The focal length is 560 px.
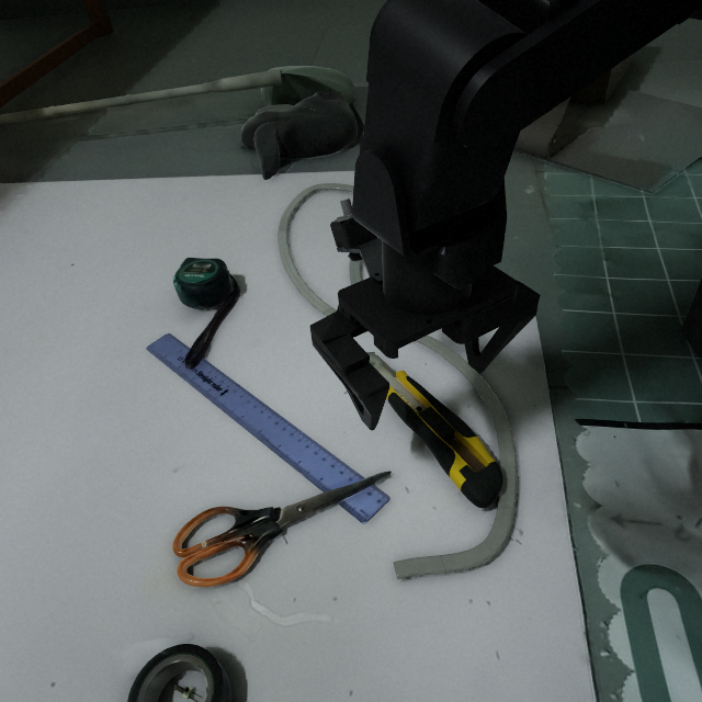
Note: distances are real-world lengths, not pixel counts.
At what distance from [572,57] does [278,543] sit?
35.8 cm

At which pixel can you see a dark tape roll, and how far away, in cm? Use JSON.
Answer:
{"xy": [168, 667], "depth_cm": 35.2}

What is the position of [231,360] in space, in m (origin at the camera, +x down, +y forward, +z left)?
(0.009, 0.572, 0.120)

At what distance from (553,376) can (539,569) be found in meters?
0.189

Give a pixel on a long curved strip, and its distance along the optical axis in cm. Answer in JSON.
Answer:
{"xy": [440, 564], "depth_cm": 39.3}

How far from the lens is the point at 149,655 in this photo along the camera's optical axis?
375 millimetres

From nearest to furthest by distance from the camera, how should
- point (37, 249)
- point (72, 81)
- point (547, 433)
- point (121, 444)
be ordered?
point (547, 433) → point (121, 444) → point (37, 249) → point (72, 81)

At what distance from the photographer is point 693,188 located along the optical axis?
72.2 centimetres

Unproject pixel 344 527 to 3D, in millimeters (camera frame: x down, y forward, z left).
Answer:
(133, 427, 5)

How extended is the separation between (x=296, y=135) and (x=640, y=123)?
0.523m

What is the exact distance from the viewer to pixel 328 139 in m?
0.876

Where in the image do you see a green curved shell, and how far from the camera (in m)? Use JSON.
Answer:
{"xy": [305, 80], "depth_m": 0.956}

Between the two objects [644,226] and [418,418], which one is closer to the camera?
[418,418]

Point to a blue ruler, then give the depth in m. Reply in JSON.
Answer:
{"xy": [304, 459], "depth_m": 0.473}

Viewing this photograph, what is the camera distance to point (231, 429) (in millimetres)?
507

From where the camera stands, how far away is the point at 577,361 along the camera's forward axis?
1.733 ft

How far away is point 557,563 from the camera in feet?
1.286

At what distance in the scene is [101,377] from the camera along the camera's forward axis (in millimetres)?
572

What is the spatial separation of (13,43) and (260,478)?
176.1cm

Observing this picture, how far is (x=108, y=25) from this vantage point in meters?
1.571

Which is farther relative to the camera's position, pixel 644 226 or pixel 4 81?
pixel 4 81
